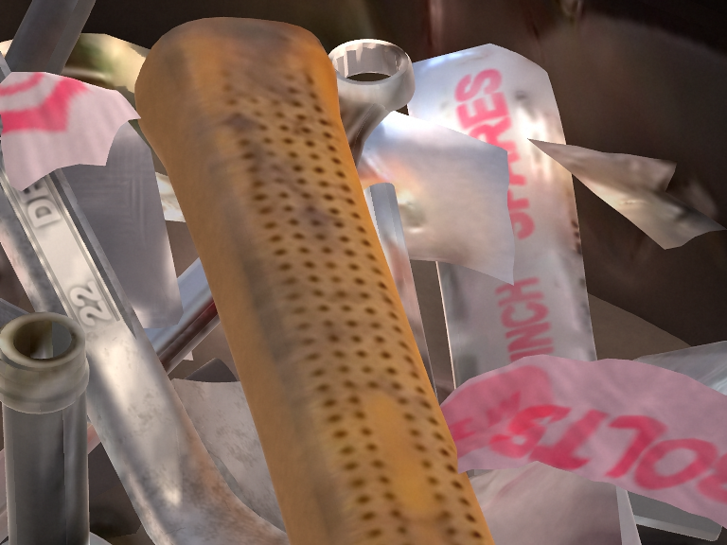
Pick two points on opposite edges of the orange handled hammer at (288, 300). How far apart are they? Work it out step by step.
True span ≈ 3.4 cm
Edge pixels: (221, 323), (388, 267)
Span in pixels = √((388 - 221)² + (323 - 267)²) = 176 px
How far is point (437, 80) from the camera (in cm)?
62.9
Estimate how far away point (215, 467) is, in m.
0.52
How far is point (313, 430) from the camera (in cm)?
49.5
